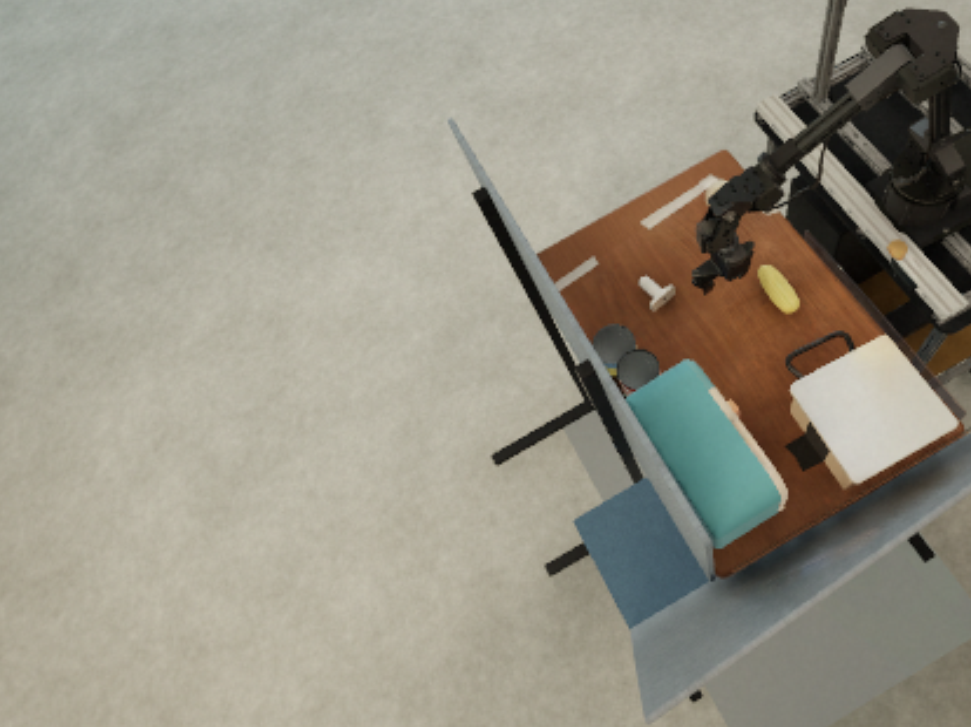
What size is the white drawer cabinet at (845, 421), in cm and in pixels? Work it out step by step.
Physical span: about 19.8 cm
Opposite edges: (793, 452), (923, 377)
Apparent span = sqrt((923 - 793)^2 + (452 - 377)^2) = 150 px
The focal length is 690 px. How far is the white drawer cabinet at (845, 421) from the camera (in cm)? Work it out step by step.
Distance = focal length * physical span / apparent span = 690 * 19.8 / 150 = 91.1 cm
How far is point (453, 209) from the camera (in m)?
2.075
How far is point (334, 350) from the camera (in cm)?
195.5
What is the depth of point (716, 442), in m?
0.839
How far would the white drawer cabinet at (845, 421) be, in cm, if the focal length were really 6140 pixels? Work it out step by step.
Distance = focal length * physical span / apparent span = 6140 * 19.8 / 150 = 810.5 cm
